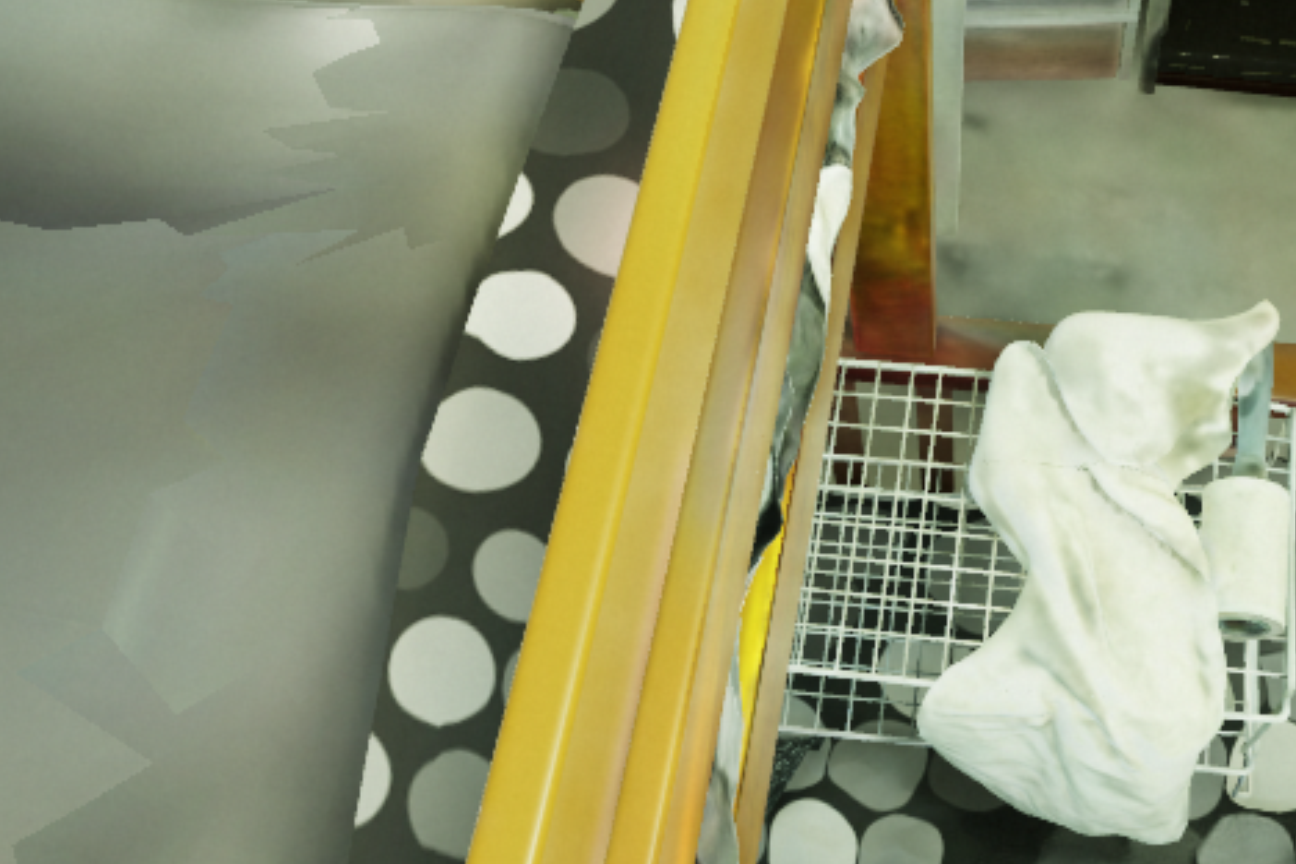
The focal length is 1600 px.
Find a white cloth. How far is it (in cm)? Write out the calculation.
Position in the image: (1045, 743)
Edge pixels: (1052, 822), (1159, 316)
Span in the image = √((1159 - 1052)² + (822 - 316)²) = 517 px
Actual span ≈ 39.6 cm
Depth = focal length · actual span / span in the image = 1600 · 39.6 / 517 = 122.6 cm
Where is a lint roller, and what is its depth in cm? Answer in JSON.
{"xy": [1228, 519], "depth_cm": 113.8}
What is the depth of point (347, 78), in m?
0.762
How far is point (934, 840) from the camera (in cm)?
143.2
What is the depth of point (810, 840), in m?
1.422
